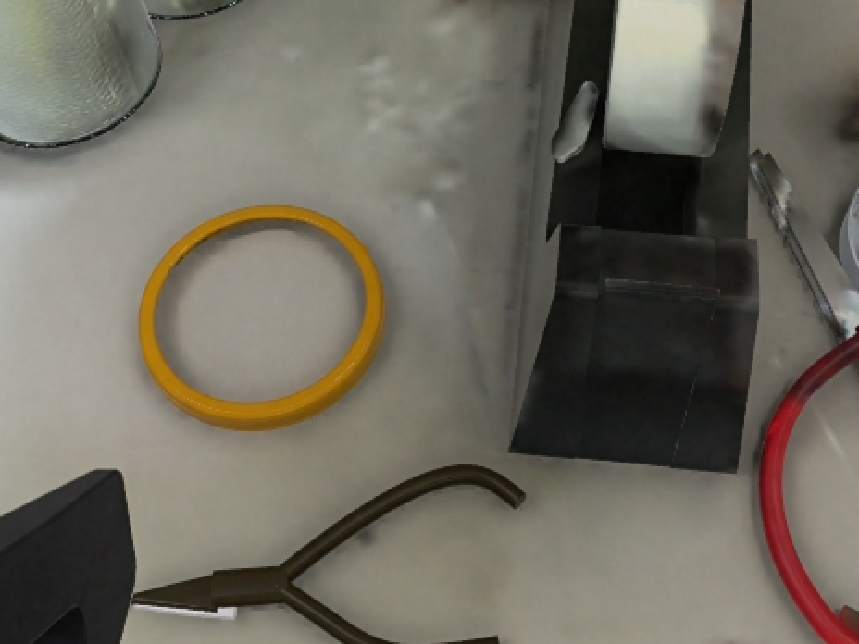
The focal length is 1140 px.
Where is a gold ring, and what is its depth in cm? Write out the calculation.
Position in the image: (186, 395)
Edges: (150, 373), (373, 261)
Apparent size = √((373 - 150)² + (373 - 261)²) = 250 px
Real size ≈ 7.4 cm
Depth = focal length · real size / apparent size = 1140 · 7.4 / 250 = 33.7 cm
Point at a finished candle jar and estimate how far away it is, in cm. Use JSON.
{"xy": [36, 58], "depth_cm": 35.9}
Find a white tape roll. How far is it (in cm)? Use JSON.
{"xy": [656, 32], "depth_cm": 27.5}
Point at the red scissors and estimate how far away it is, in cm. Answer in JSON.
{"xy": [832, 280], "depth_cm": 35.9}
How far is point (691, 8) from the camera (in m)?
0.27
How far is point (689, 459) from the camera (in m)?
0.32
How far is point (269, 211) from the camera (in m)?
0.37
